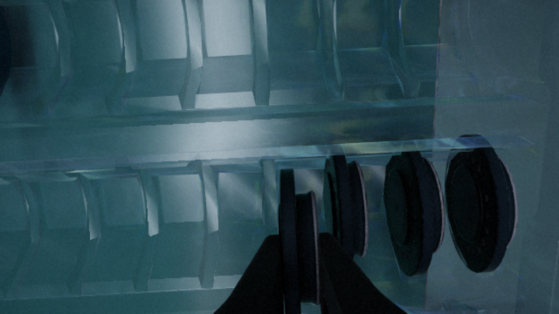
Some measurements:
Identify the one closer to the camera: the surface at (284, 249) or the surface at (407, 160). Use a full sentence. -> Of the surface at (284, 249) and the surface at (407, 160), the lower depth value goes to the surface at (284, 249).
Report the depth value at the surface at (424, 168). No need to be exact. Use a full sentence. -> The distance from the camera to the surface at (424, 168) comes out to 13 cm.
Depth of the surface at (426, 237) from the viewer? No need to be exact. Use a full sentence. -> Along the camera's viewing axis, the surface at (426, 237) is 12 cm out.
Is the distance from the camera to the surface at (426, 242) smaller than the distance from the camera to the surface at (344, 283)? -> no
